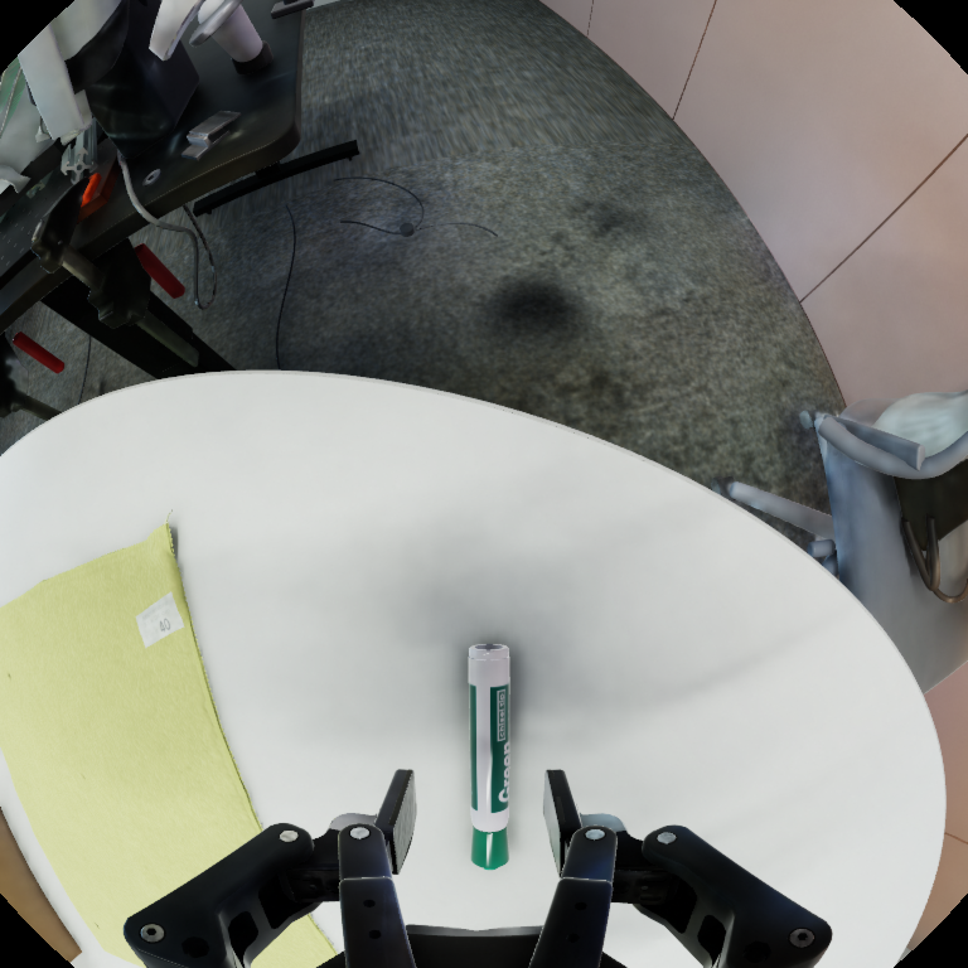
Q: how far are the fingertips from the metal bracket @ x=195, y=151?
Straight-line range from the fingertips to the metal bracket @ x=195, y=151: 42.0 cm.
For the next grasp on the grey cord @ x=194, y=240, shift left or shift right?
To bring the tool in line with the grey cord @ x=194, y=240, nudge it left.
Looking through the wrist camera, do I go up or down to face the grey cord @ x=194, y=240 head-on?
To point right at the grey cord @ x=194, y=240, the image-frame shift for the gripper is up.
What distance is the green marker @ x=487, y=788 from the robot's fingertips?
The gap from the gripper tips to the green marker @ x=487, y=788 is around 4.1 cm.
Which is closer to your fingertips, pixel x=98, y=706 or pixel x=585, y=743?
Checking pixel x=98, y=706 against pixel x=585, y=743, the one nearer my gripper is pixel x=585, y=743.
Compute the displacement from the fingertips to pixel x=56, y=555 in the end-effector frame.
Relative to the gripper's fingertips, pixel x=56, y=555 is positioned 29.6 cm left, 6.5 cm up and 6.3 cm forward.
If the gripper moves 20 cm in the direction it points, is it still short of the grey cord @ x=194, y=240, or not? Reply YES or NO.
NO
